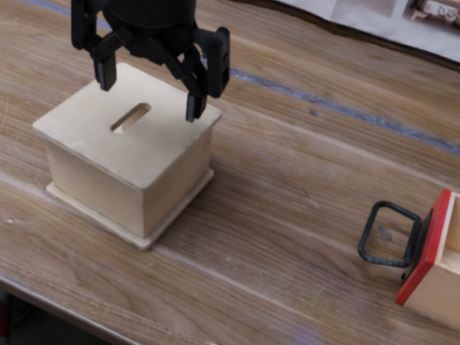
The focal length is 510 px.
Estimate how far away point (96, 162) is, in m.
0.512
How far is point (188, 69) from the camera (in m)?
0.449
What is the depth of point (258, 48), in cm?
88.1
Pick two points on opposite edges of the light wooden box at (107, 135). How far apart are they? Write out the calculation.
Real size ≈ 19.5 cm
Edges: (57, 106), (200, 191)
Size in pixels = √((200 - 57)² + (191 - 106)²) = 166 px
